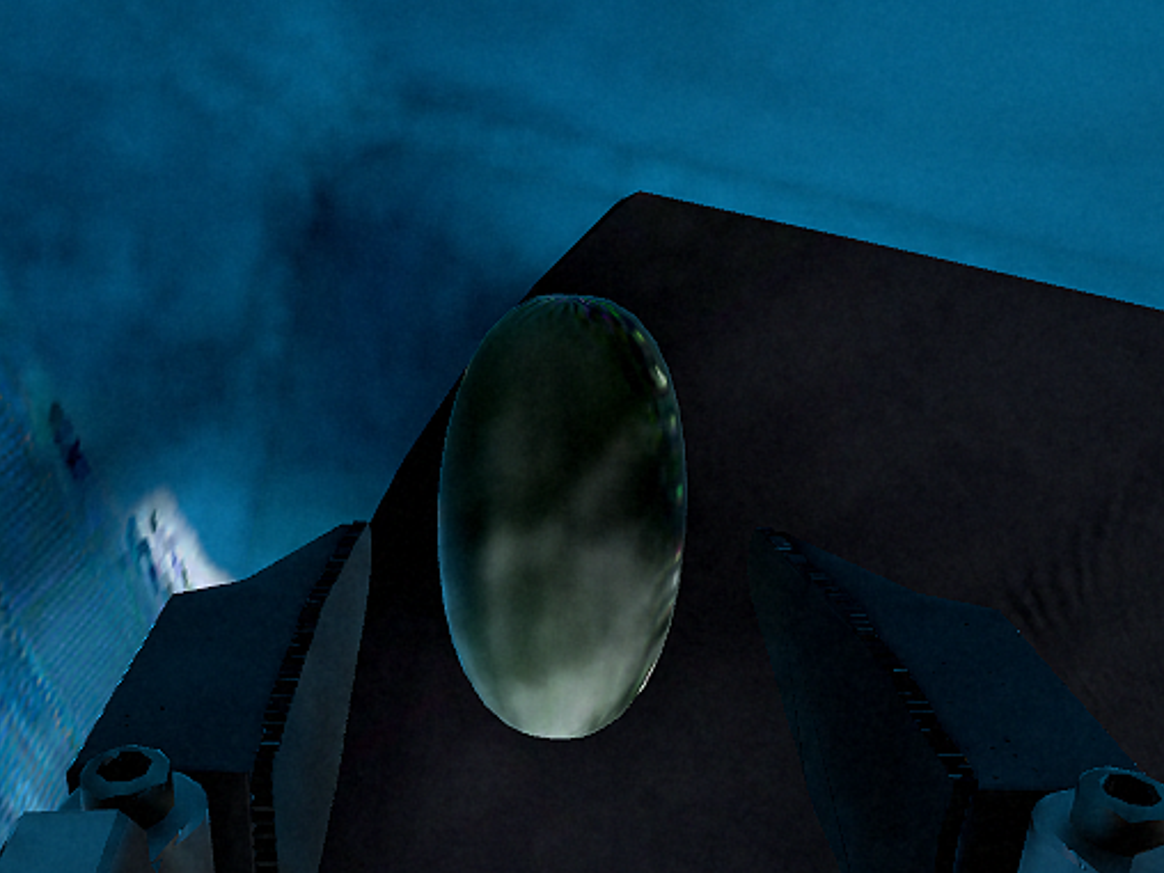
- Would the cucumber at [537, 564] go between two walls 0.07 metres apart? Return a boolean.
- True
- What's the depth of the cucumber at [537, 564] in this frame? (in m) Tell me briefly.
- From the viewpoint of this photo, the cucumber at [537, 564] is 0.125 metres away.
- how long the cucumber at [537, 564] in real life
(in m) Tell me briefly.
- From one end to the other, the cucumber at [537, 564] is roughly 0.052 metres.
